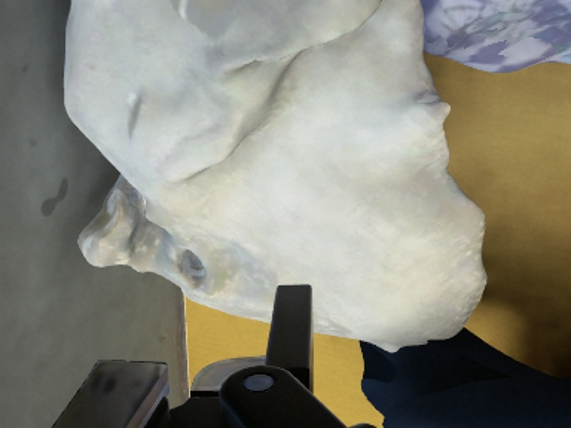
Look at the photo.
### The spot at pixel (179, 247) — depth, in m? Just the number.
0.318

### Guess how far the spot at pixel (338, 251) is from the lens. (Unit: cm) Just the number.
28.0

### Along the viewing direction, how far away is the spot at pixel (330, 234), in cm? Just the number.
27.6

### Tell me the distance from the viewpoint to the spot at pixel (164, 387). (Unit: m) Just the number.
0.115

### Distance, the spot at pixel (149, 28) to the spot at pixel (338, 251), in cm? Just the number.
9.9

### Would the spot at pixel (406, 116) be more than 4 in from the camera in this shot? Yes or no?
yes

